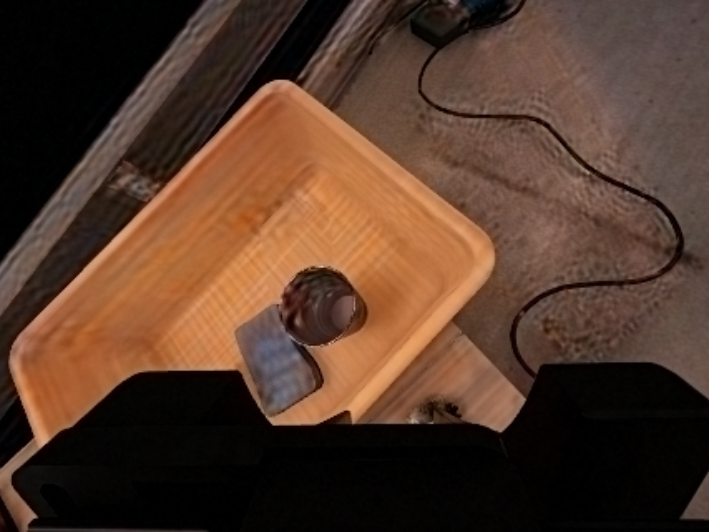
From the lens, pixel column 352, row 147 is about 27.2 centimetres away.
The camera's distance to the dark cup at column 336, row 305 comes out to 36.5 centimetres.
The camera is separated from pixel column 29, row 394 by 30.6 centimetres.
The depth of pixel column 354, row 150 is 27.4 centimetres.
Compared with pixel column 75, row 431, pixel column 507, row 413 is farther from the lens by 24.9 centimetres.
